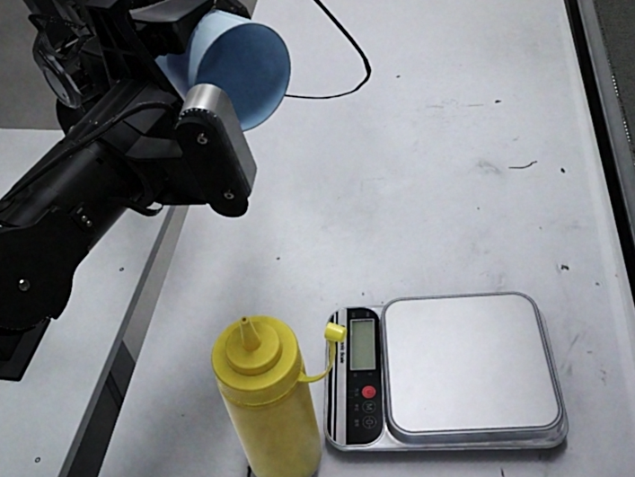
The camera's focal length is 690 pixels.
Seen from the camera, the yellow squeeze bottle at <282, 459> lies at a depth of fifty-three centimetres.
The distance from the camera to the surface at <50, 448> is sixty-three centimetres.
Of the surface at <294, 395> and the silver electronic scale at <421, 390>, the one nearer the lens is the surface at <294, 395>.
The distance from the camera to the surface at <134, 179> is forty-one centimetres.
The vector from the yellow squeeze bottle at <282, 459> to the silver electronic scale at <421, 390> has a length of thirteen centimetres.
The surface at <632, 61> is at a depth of seventy-six centimetres.
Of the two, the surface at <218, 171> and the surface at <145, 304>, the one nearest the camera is the surface at <218, 171>.
